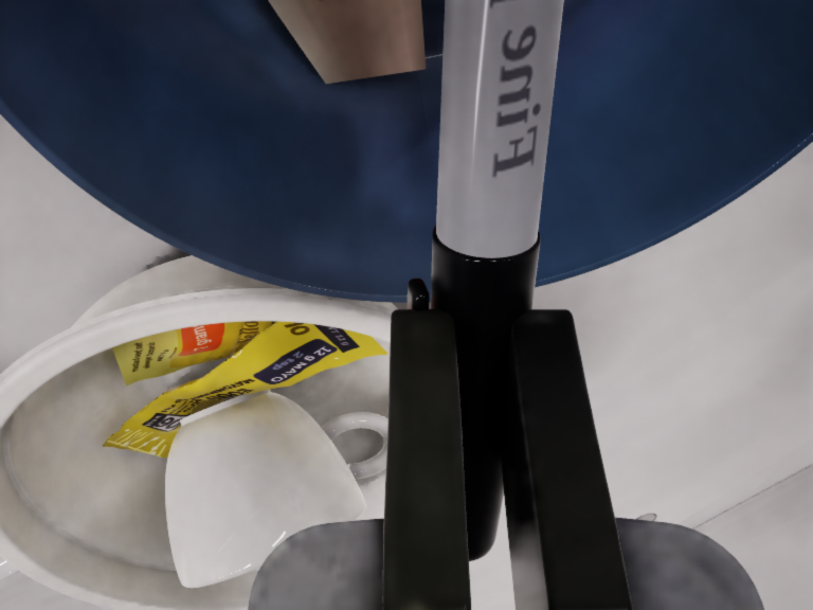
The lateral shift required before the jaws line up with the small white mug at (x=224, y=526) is 2.4 inches to the left.
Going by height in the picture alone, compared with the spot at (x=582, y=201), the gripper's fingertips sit lower.
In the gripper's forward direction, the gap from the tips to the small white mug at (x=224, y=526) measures 2.3 inches.
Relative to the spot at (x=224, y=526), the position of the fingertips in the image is higher.
